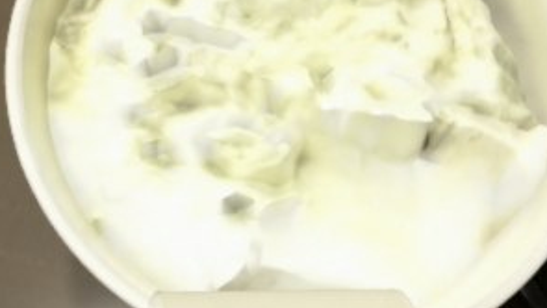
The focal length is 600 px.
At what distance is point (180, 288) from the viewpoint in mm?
157

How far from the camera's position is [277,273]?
0.171 m

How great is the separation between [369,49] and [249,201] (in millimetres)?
55

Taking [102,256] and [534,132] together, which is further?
[534,132]

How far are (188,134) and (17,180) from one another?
8.7 cm

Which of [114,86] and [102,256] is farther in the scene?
[114,86]

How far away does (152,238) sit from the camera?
0.524 ft

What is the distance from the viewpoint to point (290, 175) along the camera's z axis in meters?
0.178

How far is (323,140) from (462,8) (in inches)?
2.44

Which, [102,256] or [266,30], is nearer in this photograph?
[102,256]

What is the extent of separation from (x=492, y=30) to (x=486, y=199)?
0.054m

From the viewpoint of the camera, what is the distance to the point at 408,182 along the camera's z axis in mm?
183

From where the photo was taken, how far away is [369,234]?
0.591ft

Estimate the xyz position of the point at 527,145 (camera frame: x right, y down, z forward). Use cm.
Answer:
(7.7, -0.3, 17.6)

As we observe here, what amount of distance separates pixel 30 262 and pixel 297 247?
3.93 inches

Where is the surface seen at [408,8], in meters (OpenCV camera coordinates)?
(0.039, -0.042, 0.174)

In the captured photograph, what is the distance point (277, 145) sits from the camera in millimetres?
175

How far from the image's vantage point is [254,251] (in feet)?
0.541

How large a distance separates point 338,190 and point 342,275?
0.026 m

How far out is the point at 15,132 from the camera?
0.155 metres

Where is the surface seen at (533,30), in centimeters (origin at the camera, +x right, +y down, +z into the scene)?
(8.4, -4.0, 19.0)
